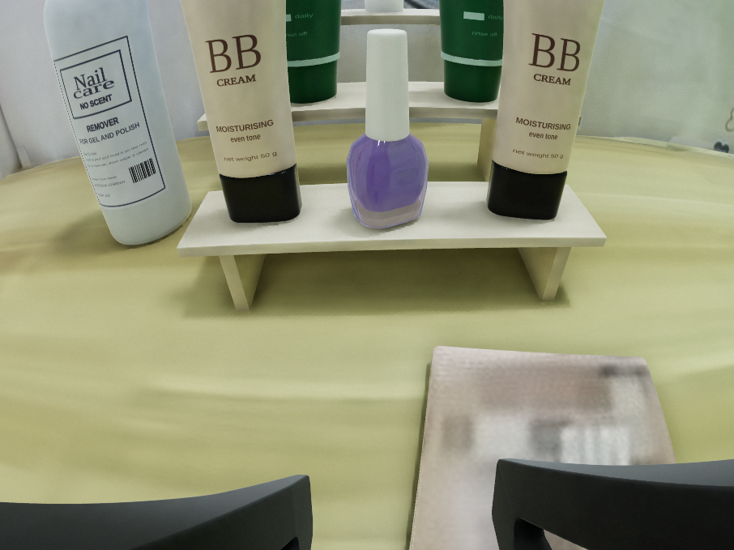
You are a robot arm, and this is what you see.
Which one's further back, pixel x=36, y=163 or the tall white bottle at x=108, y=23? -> Pixel x=36, y=163
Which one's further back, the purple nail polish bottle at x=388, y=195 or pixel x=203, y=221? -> Pixel x=203, y=221
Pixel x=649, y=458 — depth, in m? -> Roughly 0.117 m
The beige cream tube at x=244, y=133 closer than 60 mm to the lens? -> No
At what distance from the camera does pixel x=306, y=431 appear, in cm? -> Roughly 14.8 cm
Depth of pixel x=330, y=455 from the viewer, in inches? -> Roughly 5.5 in
